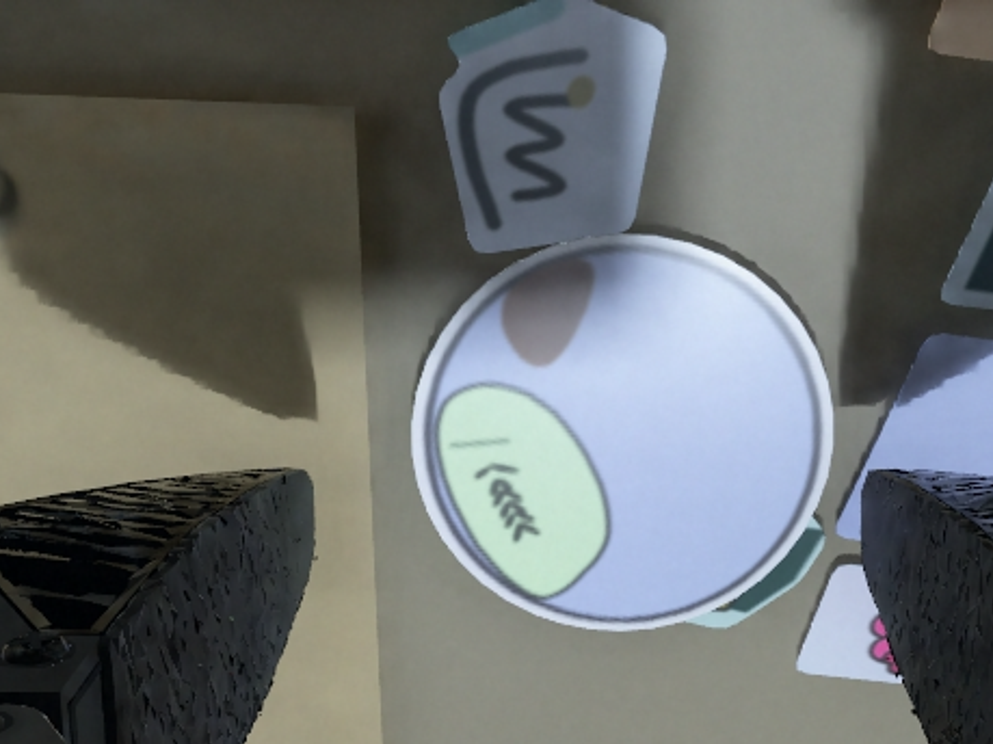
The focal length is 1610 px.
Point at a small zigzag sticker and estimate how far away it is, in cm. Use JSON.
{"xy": [535, 145], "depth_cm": 18.0}
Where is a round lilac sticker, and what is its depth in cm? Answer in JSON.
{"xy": [630, 507], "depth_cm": 20.6}
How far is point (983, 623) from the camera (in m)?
0.139
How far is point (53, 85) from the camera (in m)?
0.178
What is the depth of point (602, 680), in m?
0.229
